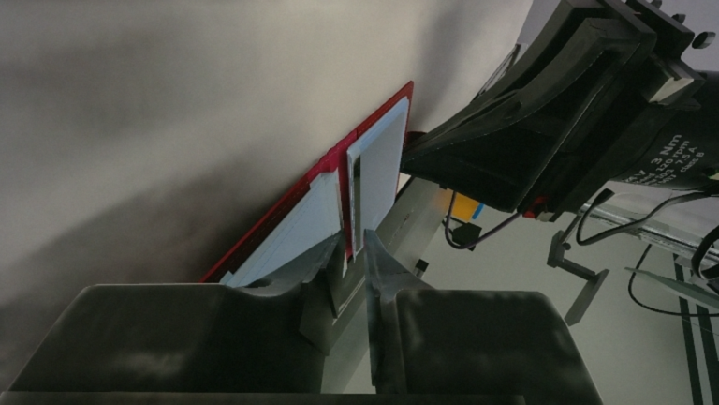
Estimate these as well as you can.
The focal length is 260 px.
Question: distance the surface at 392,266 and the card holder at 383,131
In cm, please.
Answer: 7

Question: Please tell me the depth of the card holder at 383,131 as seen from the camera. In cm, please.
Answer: 13

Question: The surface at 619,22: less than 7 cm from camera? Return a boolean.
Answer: False

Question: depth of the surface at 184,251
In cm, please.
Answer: 7

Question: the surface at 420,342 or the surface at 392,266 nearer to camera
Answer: surface at 420,342

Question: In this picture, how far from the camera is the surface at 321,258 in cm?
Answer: 10

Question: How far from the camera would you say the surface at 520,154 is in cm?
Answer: 15

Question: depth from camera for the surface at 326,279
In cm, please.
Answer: 10

